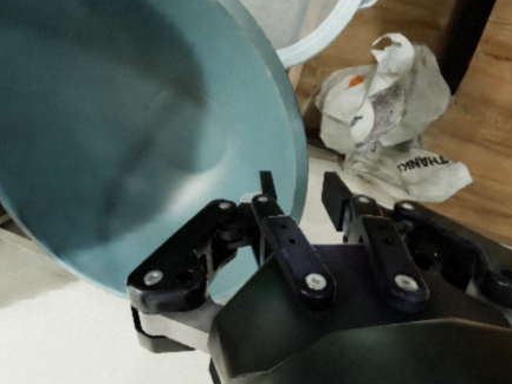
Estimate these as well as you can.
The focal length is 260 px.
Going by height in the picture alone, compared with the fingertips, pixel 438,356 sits lower.
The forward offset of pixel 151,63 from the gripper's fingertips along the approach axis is 6 in.
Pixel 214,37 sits 6 in from the gripper's fingertips.
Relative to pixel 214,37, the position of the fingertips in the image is lower.
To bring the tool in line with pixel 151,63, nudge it left.
